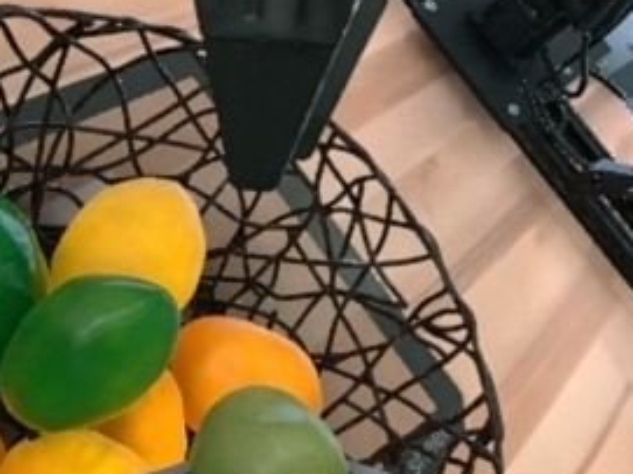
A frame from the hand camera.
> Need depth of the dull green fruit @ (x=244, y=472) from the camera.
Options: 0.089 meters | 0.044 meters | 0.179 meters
0.179 meters
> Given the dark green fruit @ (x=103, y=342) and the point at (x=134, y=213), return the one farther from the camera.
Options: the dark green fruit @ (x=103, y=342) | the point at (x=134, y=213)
the point at (x=134, y=213)
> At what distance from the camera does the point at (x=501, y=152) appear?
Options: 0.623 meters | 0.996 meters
0.623 meters
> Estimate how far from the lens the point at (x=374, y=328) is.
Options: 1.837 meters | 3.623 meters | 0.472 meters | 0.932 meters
0.472 meters
